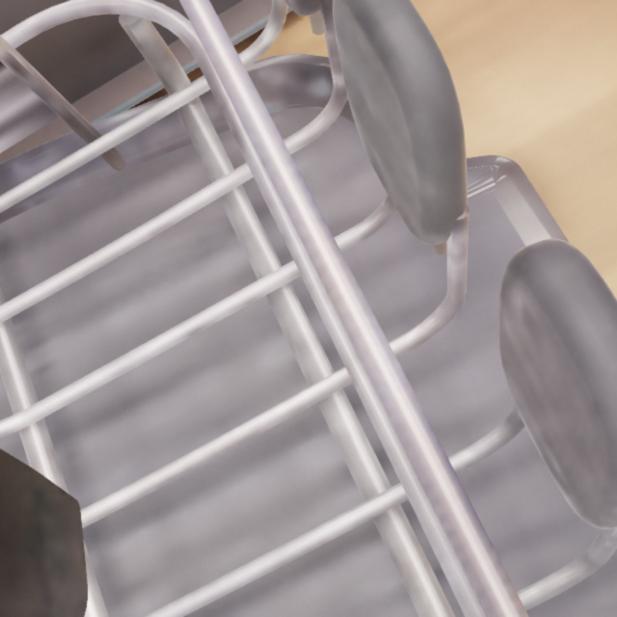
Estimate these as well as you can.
**Question:** Compute the depth of point 208,503 in camera coordinates. Use centimeters.
**Answer:** About 27.7 cm.

**Question:** I need the approach-axis distance from the fingertips to point 399,165. Use centimeters.
**Answer:** About 10.5 cm.

**Question:** To grab point 208,503, do I steer left or right?
**Answer:** Left.

